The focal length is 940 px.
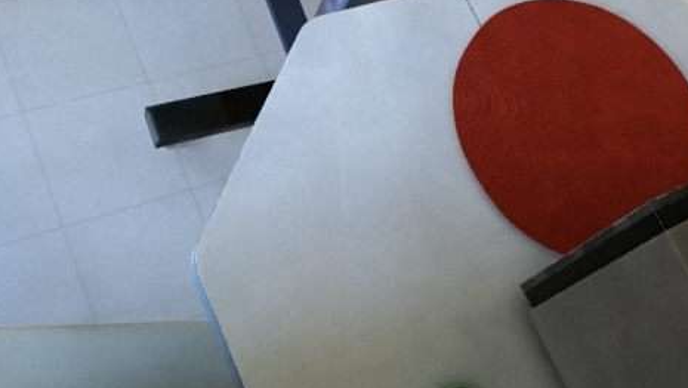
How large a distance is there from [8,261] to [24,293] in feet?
0.206

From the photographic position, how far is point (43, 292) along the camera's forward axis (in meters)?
1.658

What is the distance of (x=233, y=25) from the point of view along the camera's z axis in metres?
1.936

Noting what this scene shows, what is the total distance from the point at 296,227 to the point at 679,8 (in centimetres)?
66.8

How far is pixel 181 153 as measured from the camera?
5.937 feet

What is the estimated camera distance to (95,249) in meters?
1.705

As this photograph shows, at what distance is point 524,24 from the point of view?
121.4 centimetres

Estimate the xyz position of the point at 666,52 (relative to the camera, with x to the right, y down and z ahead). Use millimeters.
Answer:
(449, -196, 1268)

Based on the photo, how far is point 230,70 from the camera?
1899 millimetres

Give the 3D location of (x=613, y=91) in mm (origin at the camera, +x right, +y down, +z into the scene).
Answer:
(356, -136, 1216)

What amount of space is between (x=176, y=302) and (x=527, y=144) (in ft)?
2.626

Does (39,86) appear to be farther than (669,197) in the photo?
Yes

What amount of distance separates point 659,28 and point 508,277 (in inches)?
18.04

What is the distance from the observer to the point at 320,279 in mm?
1024

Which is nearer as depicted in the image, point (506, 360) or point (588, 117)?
point (506, 360)

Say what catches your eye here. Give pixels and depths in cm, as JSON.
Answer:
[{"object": "red round placemat", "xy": [604, 111], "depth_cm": 120.0}]

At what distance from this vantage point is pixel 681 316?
81.7 cm

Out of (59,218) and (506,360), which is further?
(59,218)
